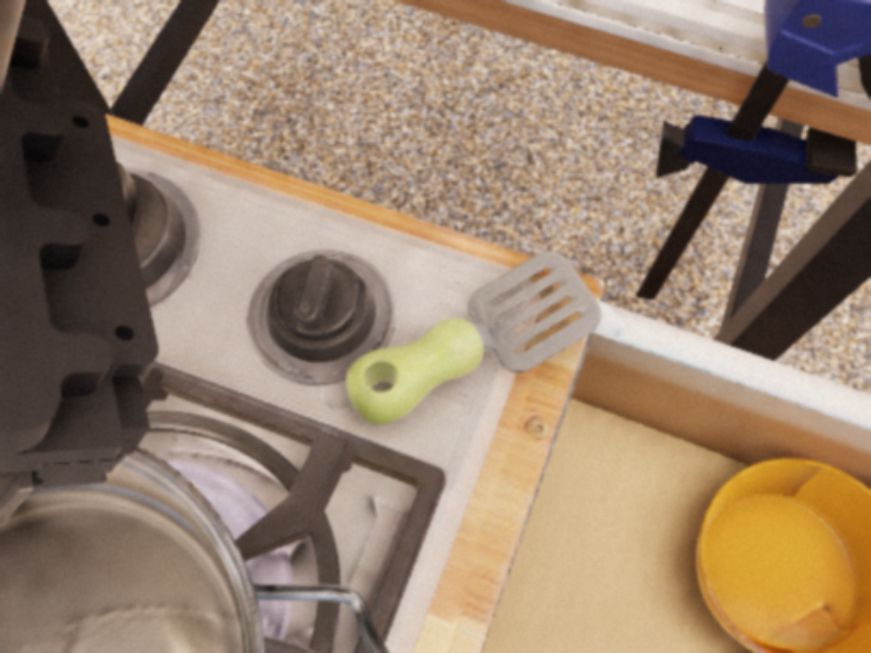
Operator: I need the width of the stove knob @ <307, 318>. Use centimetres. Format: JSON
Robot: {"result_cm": 3.5}
